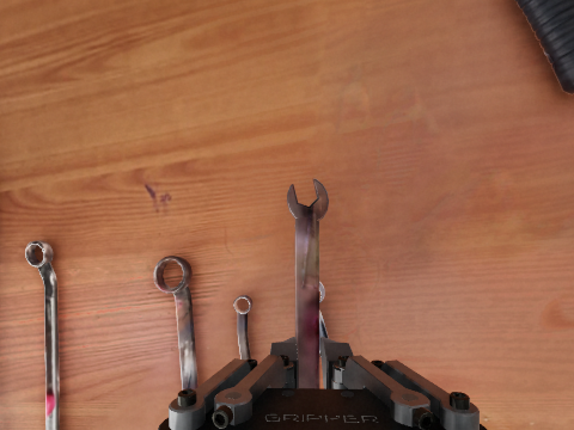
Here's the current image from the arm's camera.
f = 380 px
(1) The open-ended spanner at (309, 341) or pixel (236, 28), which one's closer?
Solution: open-ended spanner at (309, 341)
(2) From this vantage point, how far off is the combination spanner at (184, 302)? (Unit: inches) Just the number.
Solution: 11.6
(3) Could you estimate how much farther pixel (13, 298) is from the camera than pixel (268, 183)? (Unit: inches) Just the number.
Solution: 2.1
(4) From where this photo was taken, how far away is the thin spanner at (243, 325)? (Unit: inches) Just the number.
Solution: 11.2
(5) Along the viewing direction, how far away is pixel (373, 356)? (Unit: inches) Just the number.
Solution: 10.6
